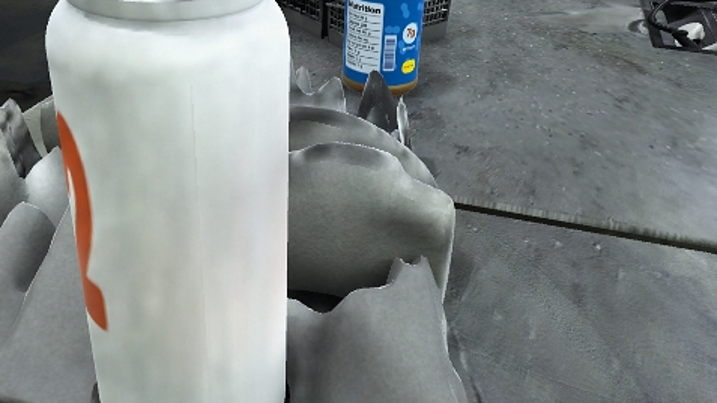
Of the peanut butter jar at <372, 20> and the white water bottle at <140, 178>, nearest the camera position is the white water bottle.
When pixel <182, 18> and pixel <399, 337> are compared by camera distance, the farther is pixel <399, 337>.
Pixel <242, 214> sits 29.3 cm from the camera.
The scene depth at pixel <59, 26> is 26.3 cm.
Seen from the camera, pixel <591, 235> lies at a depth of 55.9 cm.
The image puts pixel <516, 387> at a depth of 42.0 cm.
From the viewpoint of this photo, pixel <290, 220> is 42.3 cm away.
